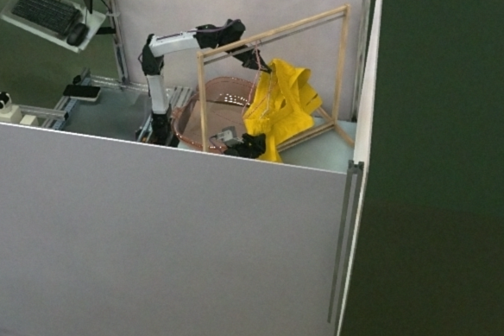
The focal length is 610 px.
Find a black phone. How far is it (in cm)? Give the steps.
Pixel: (72, 91)
Opposite edges: (64, 89), (98, 92)
Span in pixels = √((98 − 64)² + (92 − 89)²) = 34 px
Actual span ≈ 14.8 cm
Distance from the camera = focal length × actual span / span in pixels = 610 × 14.8 / 34 = 265.5 cm
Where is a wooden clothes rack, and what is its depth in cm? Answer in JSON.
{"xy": [332, 123], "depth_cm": 255.9}
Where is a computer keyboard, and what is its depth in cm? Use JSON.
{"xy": [56, 13], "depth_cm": 252.6}
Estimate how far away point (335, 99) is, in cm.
249.2
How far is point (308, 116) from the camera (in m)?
2.239
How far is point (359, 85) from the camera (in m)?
2.526
